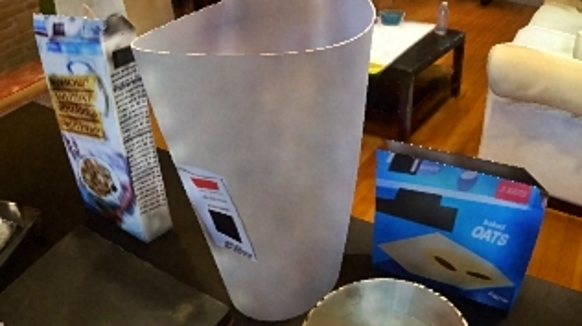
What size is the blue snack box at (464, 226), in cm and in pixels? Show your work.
Real size ≈ 18.4 cm
Opposite edges: (375, 204), (535, 244)
Apparent size = √((535 - 375)² + (244 - 204)²) = 165 px
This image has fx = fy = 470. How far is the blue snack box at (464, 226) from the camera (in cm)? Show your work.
Distance = focal length × real size / apparent size = 470 × 18.4 / 165 = 52.4 cm
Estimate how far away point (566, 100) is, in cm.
157.4
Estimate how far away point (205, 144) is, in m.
0.351
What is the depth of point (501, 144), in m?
1.822
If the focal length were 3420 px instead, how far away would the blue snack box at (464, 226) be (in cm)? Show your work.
Distance = focal length × real size / apparent size = 3420 × 18.4 / 165 = 381.4 cm
